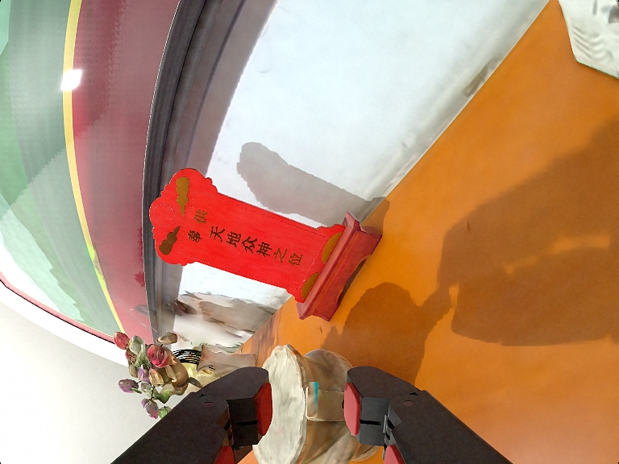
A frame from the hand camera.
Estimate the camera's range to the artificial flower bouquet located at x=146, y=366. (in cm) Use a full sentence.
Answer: The picture puts the artificial flower bouquet located at x=146, y=366 at a depth of 54.0 cm.
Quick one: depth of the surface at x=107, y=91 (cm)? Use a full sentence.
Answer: From the look of it, the surface at x=107, y=91 is 22.7 cm from the camera.
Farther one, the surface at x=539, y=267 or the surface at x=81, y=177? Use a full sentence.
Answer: As for the surface at x=539, y=267 and the surface at x=81, y=177, the farther away is the surface at x=81, y=177.
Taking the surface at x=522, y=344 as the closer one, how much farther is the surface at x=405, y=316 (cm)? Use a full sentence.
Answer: Depth-wise, the surface at x=405, y=316 exceeds the surface at x=522, y=344 by 13.6 cm.
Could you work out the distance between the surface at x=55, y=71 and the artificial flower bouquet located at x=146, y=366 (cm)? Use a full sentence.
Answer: The 3D distance between the surface at x=55, y=71 and the artificial flower bouquet located at x=146, y=366 comes to 67.2 cm.
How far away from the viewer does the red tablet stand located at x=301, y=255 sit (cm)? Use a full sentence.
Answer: The picture puts the red tablet stand located at x=301, y=255 at a depth of 38.8 cm.
